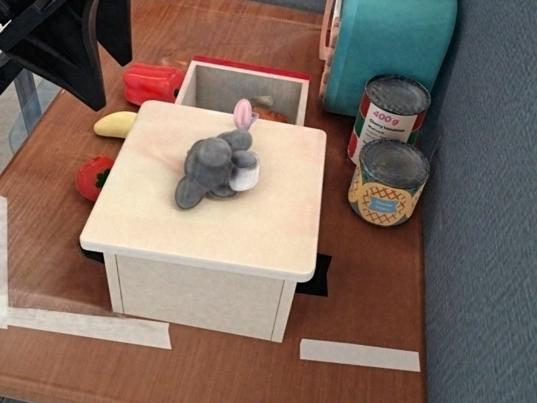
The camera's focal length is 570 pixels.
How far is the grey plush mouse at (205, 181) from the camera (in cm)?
39.8
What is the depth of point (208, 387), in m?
0.413
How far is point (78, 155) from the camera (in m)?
0.558
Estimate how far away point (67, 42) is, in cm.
39.3
